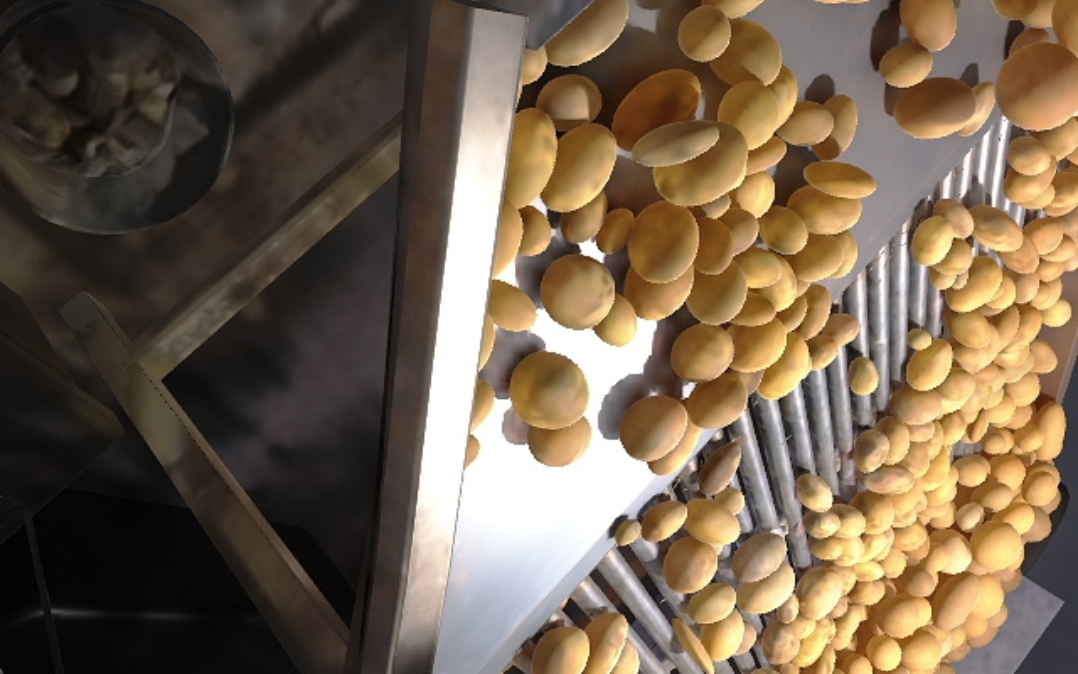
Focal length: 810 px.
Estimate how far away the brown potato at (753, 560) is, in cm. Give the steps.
True span ≈ 5.7 cm
Opposite edges: (737, 577), (779, 535)
Span in pixels = √((779 − 737)² + (577 − 535)²) = 59 px
Depth = focal length × true span / span in pixels = 810 × 5.7 / 59 = 78.3 cm
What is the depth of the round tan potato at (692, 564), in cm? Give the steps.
True span ≈ 4.3 cm
Opposite edges: (663, 564), (717, 564)
Span in pixels = 717 − 663 = 54 px
Depth = focal length × true span / span in pixels = 810 × 4.3 / 54 = 64.5 cm
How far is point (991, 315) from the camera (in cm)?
92.1
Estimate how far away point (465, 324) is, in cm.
33.7
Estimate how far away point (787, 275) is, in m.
0.529
